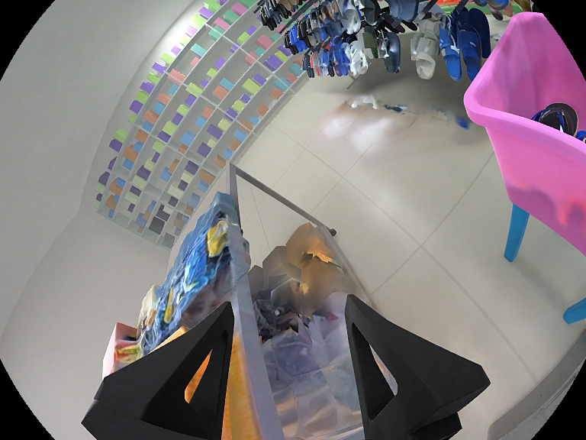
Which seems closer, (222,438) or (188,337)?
(188,337)

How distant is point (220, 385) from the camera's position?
77 millimetres

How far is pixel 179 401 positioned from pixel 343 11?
131.8 cm

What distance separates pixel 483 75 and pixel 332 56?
4.998 feet

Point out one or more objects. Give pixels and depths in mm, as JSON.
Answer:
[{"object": "blue packs", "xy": [189, 301], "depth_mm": 382}, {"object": "hanging blue slides", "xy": [471, 40], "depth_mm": 445}, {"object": "hanging beige slides", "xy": [429, 46], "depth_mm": 644}, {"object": "blue stool", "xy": [516, 219], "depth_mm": 382}]

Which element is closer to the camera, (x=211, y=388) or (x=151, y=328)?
(x=211, y=388)

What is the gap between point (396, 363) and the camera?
5.1cm

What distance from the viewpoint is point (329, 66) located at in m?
1.49

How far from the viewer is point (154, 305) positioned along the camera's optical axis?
0.60 m

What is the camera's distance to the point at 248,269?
37.0 centimetres

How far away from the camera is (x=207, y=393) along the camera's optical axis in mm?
73

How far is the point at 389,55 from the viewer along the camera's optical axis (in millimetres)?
878

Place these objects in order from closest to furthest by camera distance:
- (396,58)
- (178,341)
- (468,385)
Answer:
(468,385)
(178,341)
(396,58)

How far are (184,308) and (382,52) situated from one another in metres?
1.40

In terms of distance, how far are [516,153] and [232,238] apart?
0.50 meters

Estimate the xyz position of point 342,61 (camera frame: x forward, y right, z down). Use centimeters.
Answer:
(120.8, 33.4, -105.9)

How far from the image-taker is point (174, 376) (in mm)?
46

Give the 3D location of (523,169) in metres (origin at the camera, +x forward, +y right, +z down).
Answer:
(0.208, 0.358, -0.079)
